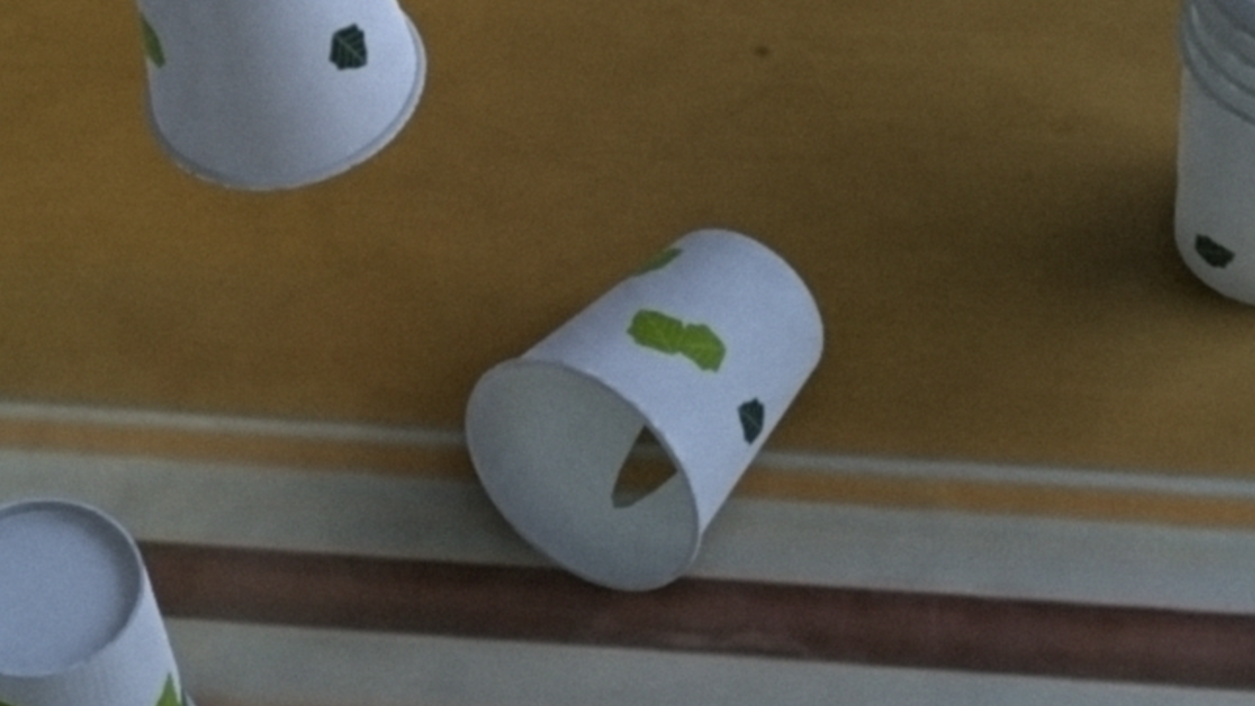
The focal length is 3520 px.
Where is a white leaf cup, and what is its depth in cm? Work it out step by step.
Position in the image: (683, 358)
Opposite edges: (537, 548), (735, 232)
Size in pixels = sqrt((735 - 537)^2 + (548 - 232)^2) = 373 px
Physical size: about 10.1 cm
Depth = focal length * physical size / size in pixels = 3520 * 10.1 / 373 = 95.3 cm
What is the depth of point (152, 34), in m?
0.869
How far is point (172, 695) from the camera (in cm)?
87.3
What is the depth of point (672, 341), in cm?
92.1
